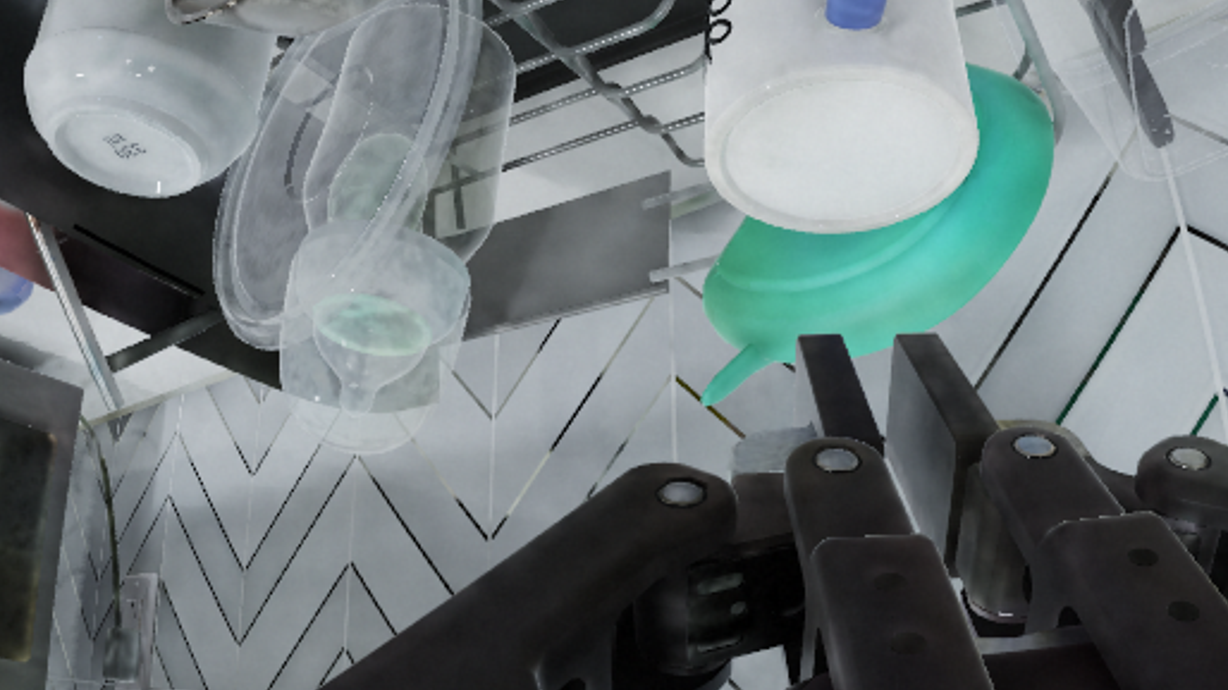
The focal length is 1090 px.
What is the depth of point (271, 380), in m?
0.47
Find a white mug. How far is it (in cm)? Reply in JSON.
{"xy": [808, 96], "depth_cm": 29.6}
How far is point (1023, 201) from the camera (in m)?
0.33
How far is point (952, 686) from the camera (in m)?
0.08
